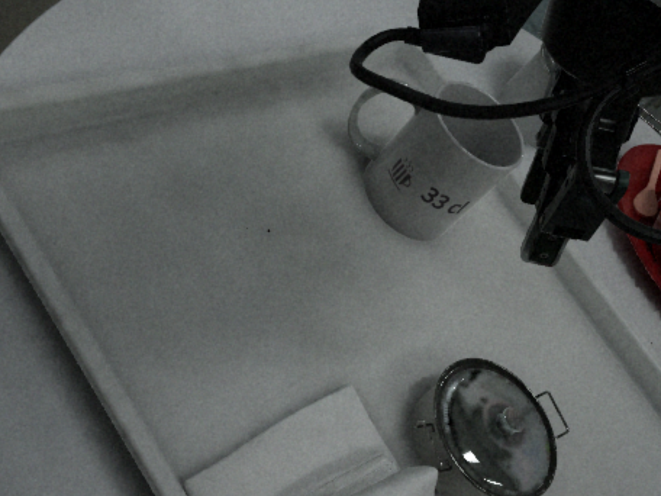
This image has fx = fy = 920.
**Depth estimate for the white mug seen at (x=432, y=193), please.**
66.6 centimetres.

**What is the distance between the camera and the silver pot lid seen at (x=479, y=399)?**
58.7 centimetres.

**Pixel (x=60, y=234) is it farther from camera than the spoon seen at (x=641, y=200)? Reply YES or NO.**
NO.

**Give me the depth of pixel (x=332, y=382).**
58.9 centimetres.

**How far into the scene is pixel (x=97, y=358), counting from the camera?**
48.1 centimetres.

